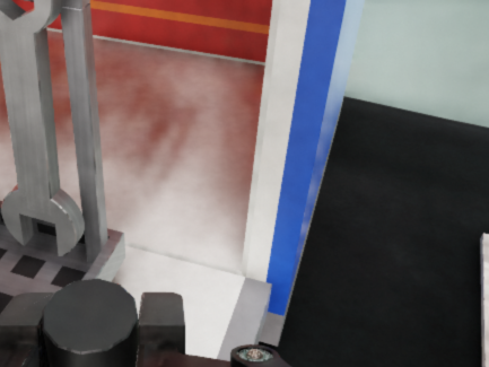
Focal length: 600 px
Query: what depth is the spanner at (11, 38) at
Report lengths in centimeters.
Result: 11.8
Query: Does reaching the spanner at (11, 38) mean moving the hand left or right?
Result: left
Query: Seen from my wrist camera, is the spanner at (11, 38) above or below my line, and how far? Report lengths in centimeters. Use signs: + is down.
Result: -5.8
